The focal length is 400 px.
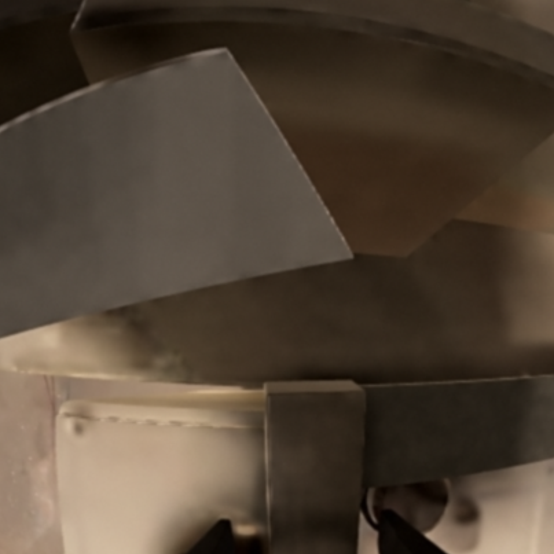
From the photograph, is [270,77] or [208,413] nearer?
[270,77]

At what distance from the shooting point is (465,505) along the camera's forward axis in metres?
0.12

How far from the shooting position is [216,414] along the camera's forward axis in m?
0.12

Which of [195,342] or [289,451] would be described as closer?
[289,451]

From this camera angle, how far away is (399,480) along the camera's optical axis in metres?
0.10

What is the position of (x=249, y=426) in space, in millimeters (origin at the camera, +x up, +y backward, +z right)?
(-48, -122, -10)

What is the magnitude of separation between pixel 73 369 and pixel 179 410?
0.122 feet

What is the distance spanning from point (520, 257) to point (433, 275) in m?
0.04

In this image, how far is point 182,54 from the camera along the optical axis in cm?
3.4

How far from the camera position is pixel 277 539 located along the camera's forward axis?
86mm

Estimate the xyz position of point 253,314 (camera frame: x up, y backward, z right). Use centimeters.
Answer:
(-1.1, -11.6, -0.7)

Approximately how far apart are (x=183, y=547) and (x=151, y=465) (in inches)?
1.19

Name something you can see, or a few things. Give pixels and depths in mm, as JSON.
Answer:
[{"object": "grey try square", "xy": [337, 422], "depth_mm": 89}]

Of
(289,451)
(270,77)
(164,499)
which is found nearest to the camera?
(270,77)

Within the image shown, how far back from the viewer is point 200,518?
111 mm

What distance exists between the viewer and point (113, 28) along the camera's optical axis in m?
0.03

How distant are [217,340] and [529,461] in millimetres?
105

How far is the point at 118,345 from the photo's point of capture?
111 millimetres
